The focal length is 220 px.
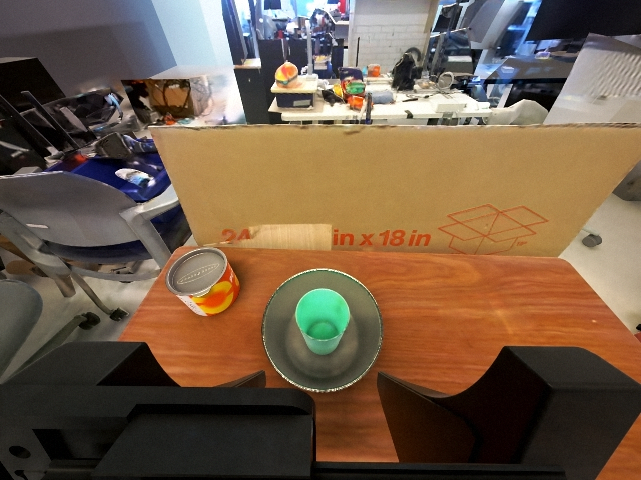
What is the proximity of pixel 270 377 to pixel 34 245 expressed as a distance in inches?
34.30

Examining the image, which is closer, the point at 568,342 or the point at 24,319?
the point at 568,342

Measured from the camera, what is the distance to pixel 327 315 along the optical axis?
0.801 ft

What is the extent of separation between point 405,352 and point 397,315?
4.2cm

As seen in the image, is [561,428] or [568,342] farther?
[568,342]

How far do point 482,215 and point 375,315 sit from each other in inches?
9.49

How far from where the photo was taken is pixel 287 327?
0.253m

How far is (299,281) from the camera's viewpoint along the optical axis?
0.251m

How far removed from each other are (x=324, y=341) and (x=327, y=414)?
8.3 centimetres

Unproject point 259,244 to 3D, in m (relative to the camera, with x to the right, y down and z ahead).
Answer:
(-0.103, 0.008, 0.361)

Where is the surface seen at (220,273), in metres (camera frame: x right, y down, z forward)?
(-0.116, 0.039, 0.249)

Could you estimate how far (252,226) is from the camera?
338mm

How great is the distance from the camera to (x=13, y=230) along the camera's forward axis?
0.575 m

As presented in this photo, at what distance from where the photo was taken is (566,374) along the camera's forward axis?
4.2cm

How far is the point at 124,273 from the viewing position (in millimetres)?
1126

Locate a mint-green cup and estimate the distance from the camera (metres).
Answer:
(321,326), 0.251 metres

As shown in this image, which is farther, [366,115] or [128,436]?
[366,115]

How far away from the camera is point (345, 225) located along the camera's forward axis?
33.6 centimetres

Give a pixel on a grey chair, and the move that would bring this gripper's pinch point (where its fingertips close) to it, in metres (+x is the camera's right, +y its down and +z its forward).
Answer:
(101,219), offset (-0.563, -0.143, 0.409)
